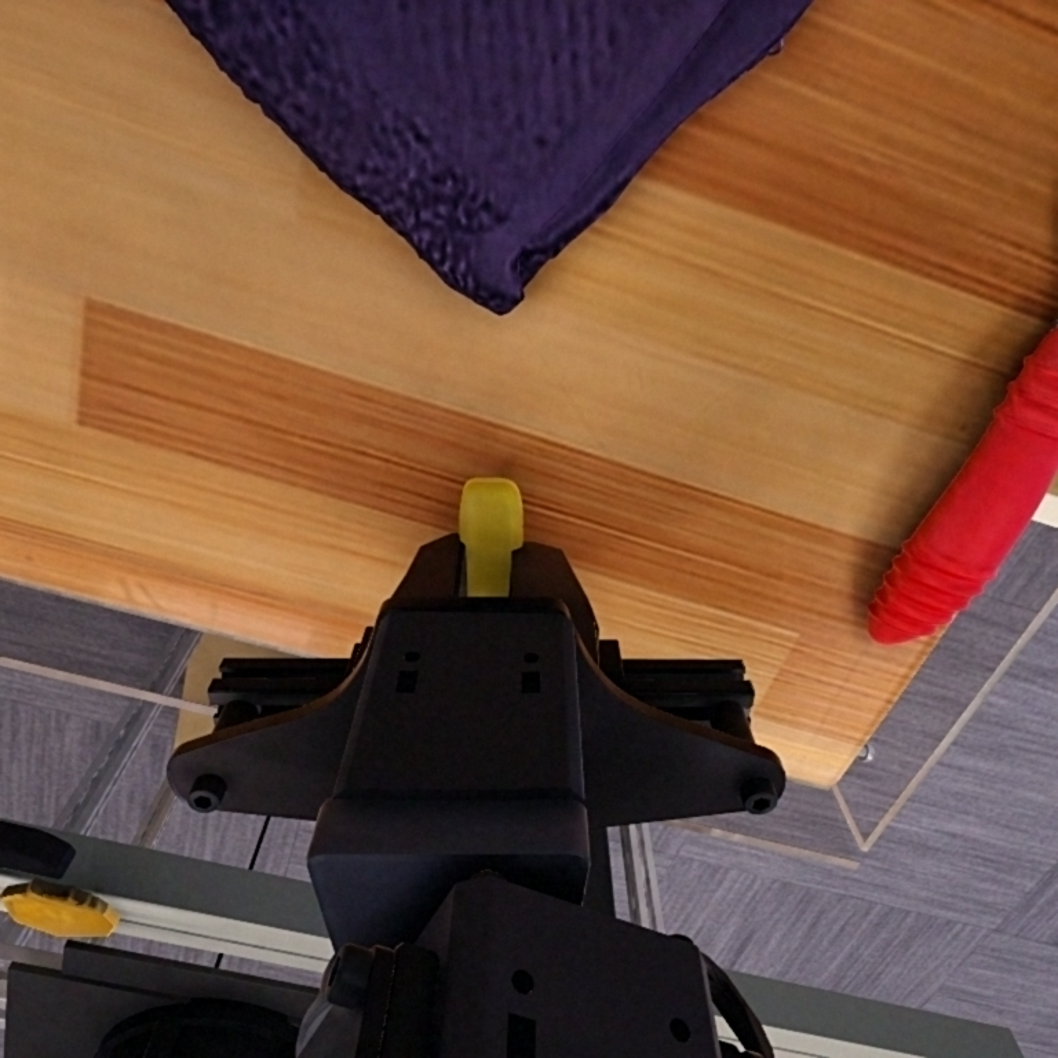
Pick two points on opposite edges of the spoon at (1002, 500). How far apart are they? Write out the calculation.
True span ≈ 2.0 cm
Edges: (958, 472), (1030, 519)
Span in the image = √((1030 − 958)² + (519 − 472)²) = 86 px
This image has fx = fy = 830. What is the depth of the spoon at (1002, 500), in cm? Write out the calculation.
Depth = focal length × true span ÷ span in the image = 830 × 2.0 ÷ 86 = 19.3 cm
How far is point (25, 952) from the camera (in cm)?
31.0
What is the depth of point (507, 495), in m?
0.179
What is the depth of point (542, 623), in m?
0.120
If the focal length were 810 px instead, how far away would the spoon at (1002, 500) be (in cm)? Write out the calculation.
Depth = focal length × true span ÷ span in the image = 810 × 2.0 ÷ 86 = 18.8 cm
